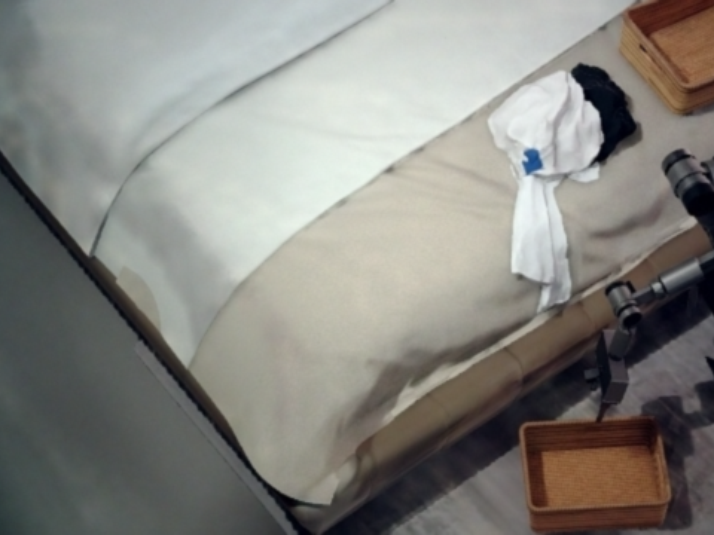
From the lens, the white clothes at <540, 121> are about fourteen feet away.
The estimated depth of the black clothes at <603, 101> from the camera is fourteen feet.
The z-distance from the camera to the spot at pixel <237, 367> is thirteen feet.
The spot at pixel <497, 97> lies at roughly fourteen feet from the camera.
The scene depth at the spot at pixel <446, 361> is thirteen feet.
The camera sees the spot at pixel <286, 468> at a depth of thirteen feet.
